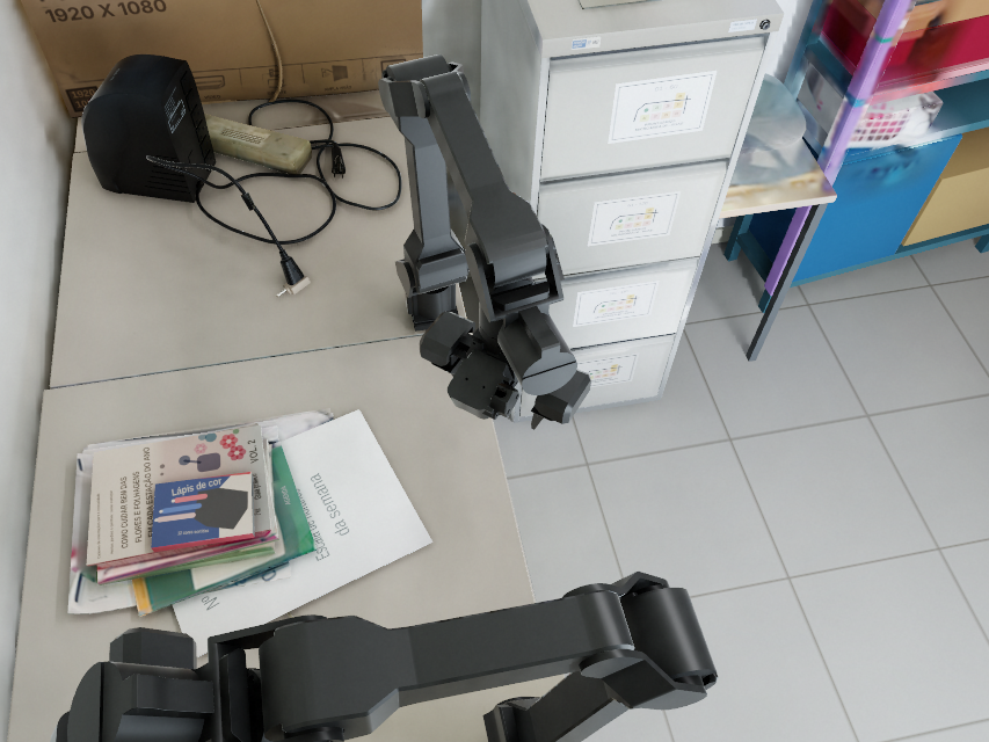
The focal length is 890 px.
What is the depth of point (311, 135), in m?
1.493
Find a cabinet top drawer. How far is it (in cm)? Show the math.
Pixel: (670, 81)
Opposite edges: (545, 119), (748, 96)
Apparent size = √((748 − 545)² + (119 − 96)²) = 204 px
Real size ≈ 43.2 cm
Depth = focal length × real size ÷ apparent size = 890 × 43.2 ÷ 204 = 188.5 cm
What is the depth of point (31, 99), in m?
1.366
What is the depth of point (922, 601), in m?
2.418
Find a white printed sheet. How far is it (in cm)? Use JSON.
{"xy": [364, 513], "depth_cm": 108.9}
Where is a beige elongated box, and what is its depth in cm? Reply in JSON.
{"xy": [292, 159], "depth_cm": 140.7}
